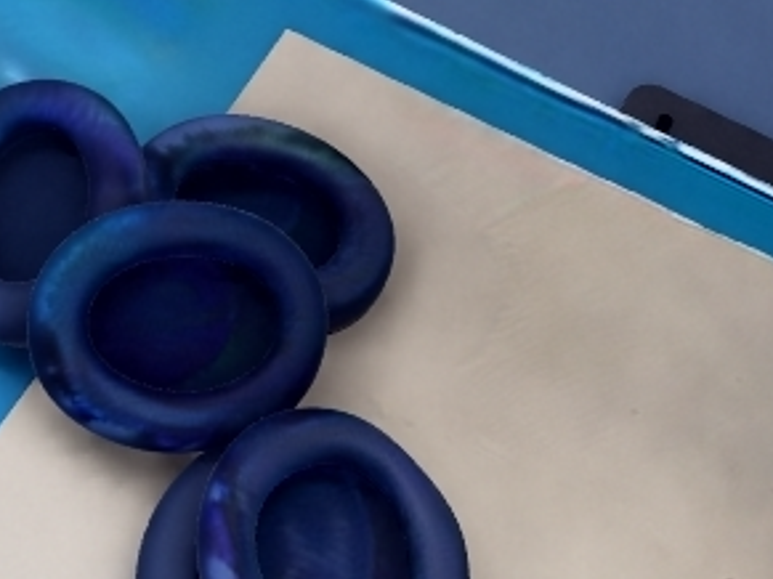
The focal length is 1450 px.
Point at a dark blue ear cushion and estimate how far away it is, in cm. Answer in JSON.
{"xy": [301, 572], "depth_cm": 45.3}
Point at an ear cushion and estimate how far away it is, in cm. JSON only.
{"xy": [139, 309], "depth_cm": 47.9}
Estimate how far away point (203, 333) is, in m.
0.484
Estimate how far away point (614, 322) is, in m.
0.538
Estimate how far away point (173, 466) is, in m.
0.489
